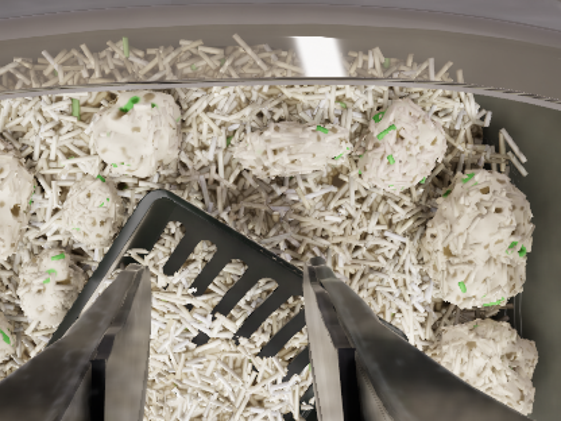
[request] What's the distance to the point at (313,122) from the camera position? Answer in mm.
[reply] About 203 millimetres.
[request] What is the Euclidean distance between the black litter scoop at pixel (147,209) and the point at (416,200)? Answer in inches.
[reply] Close to 4 inches.
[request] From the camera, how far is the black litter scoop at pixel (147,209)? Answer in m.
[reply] Roughly 0.19 metres from the viewpoint.
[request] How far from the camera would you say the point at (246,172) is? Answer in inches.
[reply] 8 inches from the camera.
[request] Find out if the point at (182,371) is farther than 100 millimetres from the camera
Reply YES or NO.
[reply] YES.
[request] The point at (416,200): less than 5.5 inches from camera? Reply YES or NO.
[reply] NO.
